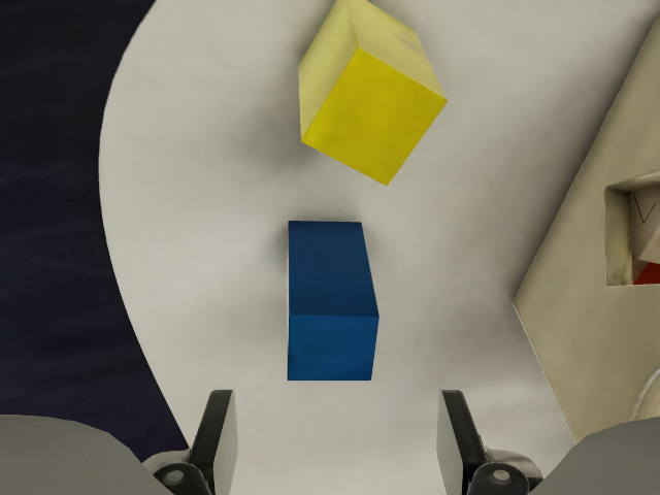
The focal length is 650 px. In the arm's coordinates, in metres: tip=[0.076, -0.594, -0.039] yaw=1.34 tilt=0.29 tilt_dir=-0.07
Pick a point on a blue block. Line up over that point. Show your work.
Blue block: pixel (318, 287)
Where the gripper would land: (332, 349)
Error right in the picture: about -0.003 m
Error up in the picture: about 0.015 m
Picture right, in the arm's axes = (cos(yaw), sin(yaw)) = (cos(1.34), sin(1.34)) = (0.229, 0.973)
Picture up, in the arm's axes = (-sin(yaw), cos(yaw)) = (-0.973, 0.229)
Move = error right * picture right + error up * picture up = -0.003 * (0.229, 0.973) + 0.015 * (-0.973, 0.229) = (-0.015, 0.001) m
New position = tip + move = (0.076, -0.594) + (-0.015, 0.001) = (0.061, -0.593) m
Distance to move = sqrt((-0.015)^2 + 0.001^2) = 0.015 m
Lined up before moving (within 0.02 m)? 0.015 < 0.02, so yes
